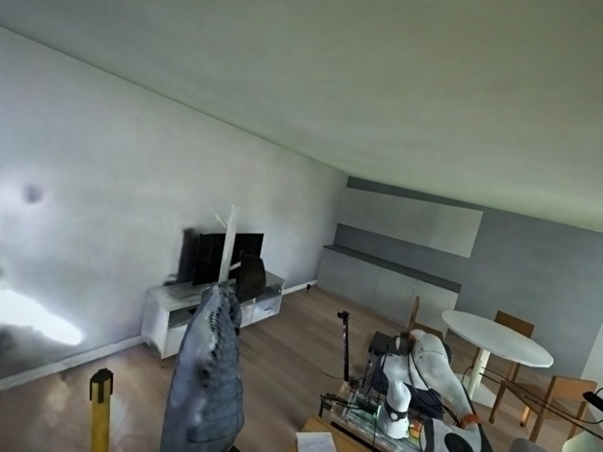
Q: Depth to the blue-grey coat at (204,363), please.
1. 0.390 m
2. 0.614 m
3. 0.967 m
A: 3
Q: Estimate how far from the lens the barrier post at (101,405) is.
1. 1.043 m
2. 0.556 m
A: 1
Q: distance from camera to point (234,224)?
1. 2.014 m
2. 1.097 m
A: 2
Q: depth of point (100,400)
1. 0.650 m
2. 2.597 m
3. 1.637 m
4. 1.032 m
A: 4
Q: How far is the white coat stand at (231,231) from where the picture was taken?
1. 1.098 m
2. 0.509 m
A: 1
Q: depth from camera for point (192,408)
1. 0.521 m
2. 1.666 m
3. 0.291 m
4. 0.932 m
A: 4
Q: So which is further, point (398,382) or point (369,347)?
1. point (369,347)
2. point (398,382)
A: 1
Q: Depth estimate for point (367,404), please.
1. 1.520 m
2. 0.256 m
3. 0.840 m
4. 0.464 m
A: 1
